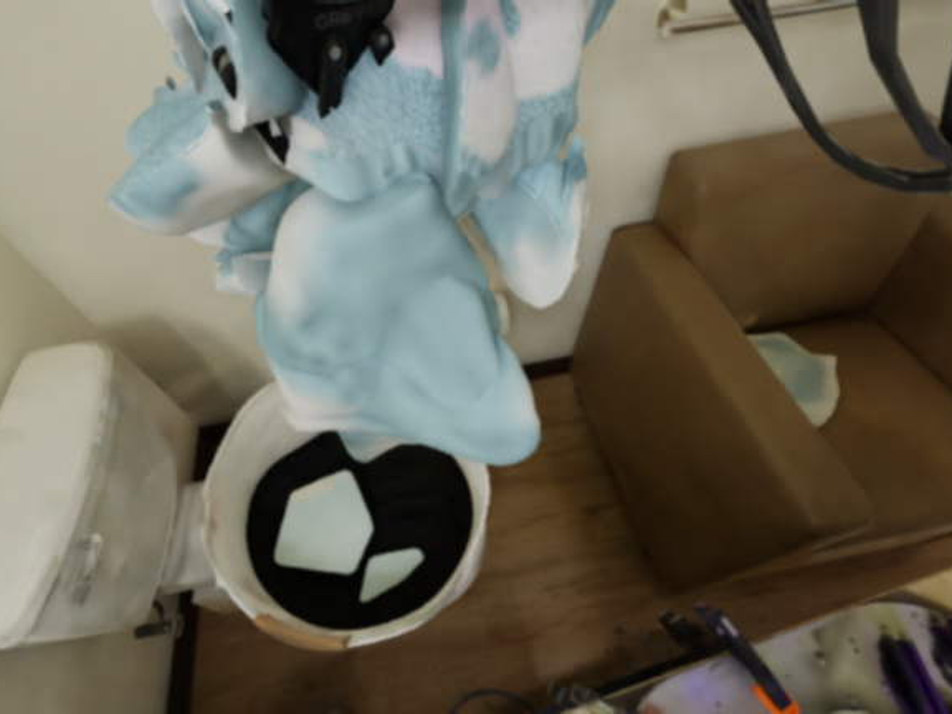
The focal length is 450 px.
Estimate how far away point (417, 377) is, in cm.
35.0
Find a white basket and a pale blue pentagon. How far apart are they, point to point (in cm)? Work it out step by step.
White basket: pixel (227, 496), depth: about 72.9 cm
Pale blue pentagon: pixel (313, 533), depth: about 74.7 cm
Gap in the image plane: about 14.9 cm
Depth gap = 74.7 - 72.9 = 1.8 cm
Distance = sqrt(gap in the image plane^2 + depth gap^2) = sqrt(14.9^2 + 1.8^2) = 15.0 cm
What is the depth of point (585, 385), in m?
1.431
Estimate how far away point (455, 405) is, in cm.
35.1
